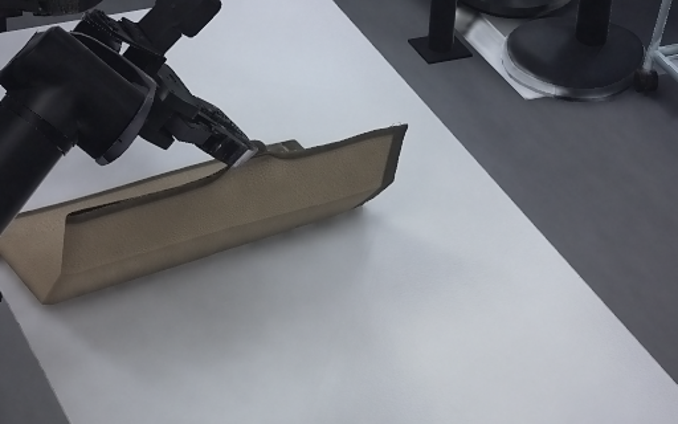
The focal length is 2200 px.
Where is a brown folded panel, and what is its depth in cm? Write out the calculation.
Location: (282, 182)
Endpoints: (10, 266), (402, 144)
Size in pixels = √((402 - 10)² + (266 - 144)²) = 411 px
True size ≈ 44.0 cm
Distance from the camera = focal length · true size / size in pixels = 2200 · 44.0 / 411 = 235.5 cm
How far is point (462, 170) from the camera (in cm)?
256.4
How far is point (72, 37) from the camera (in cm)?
197.6
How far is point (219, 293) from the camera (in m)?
2.339
